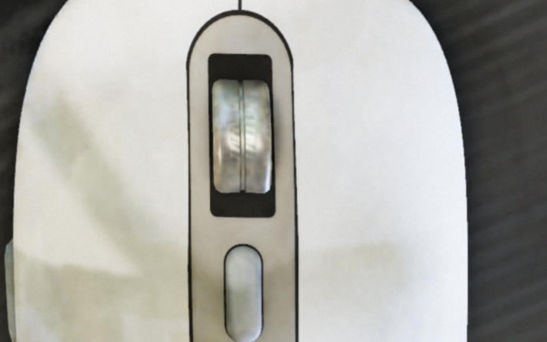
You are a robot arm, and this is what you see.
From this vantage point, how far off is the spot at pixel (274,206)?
About 14 cm from the camera.
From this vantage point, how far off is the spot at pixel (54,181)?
About 14 cm from the camera.
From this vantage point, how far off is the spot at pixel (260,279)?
About 13 cm from the camera.
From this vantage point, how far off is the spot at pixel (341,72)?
About 14 cm from the camera.
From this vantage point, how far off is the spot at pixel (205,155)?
About 14 cm from the camera.
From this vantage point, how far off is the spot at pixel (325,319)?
About 14 cm from the camera.
